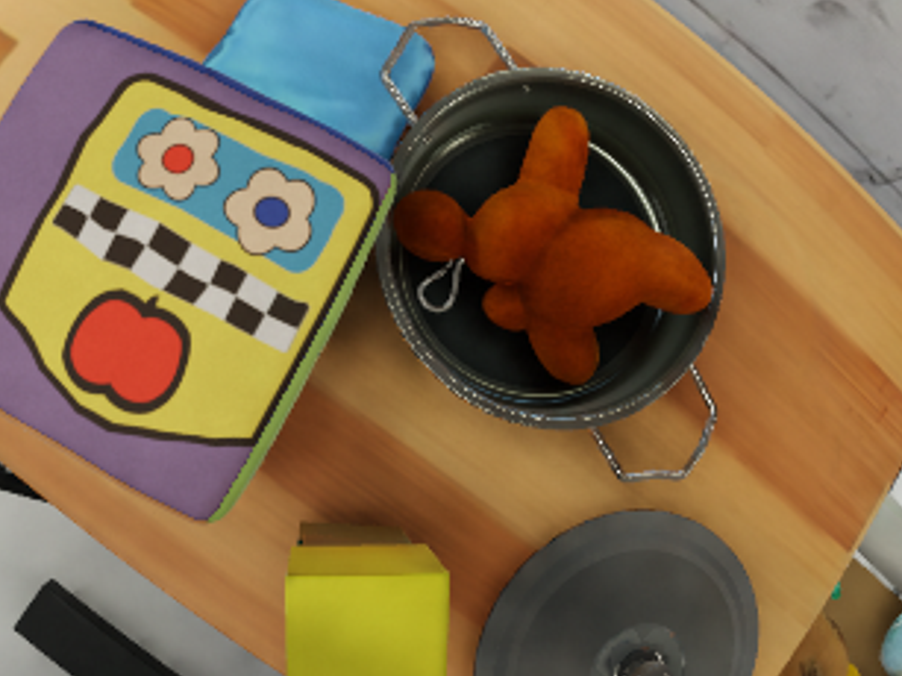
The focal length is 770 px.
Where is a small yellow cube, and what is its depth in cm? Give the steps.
Location: (374, 624)
Edges: (285, 636), (445, 636)
Span in pixels = 445 - 285 = 160 px
Actual span ≈ 2.8 cm
Distance = focal length · actual span / span in pixels = 770 · 2.8 / 160 = 13.5 cm
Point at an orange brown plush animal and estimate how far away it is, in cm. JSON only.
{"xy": [562, 263], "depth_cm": 19.3}
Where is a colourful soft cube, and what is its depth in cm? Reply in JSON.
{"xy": [177, 227], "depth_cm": 13.7}
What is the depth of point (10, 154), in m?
0.137
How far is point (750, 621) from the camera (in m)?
0.217
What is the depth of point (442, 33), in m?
0.225
